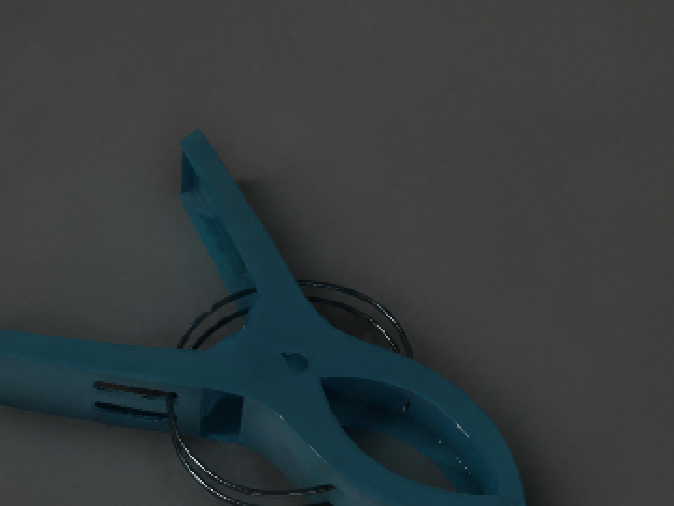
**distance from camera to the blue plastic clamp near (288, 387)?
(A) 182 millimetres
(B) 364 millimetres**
B

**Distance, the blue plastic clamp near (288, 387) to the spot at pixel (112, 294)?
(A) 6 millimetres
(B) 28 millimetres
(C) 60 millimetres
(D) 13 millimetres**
C

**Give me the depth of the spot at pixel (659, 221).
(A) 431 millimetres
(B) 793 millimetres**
A

